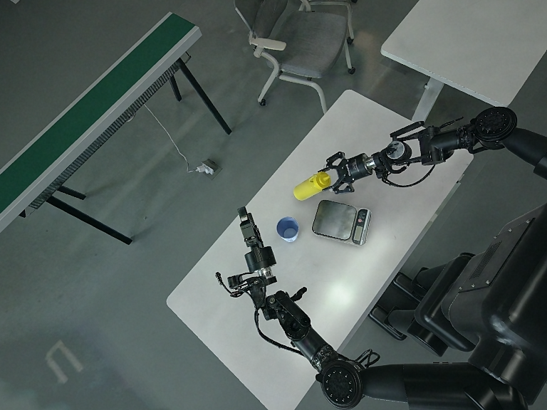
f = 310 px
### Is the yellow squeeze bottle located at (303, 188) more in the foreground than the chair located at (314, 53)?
yes

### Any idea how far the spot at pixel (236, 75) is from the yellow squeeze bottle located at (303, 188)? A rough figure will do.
1.7m

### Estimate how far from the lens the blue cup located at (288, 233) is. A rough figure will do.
1.2m

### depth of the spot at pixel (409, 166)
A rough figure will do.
1.2m

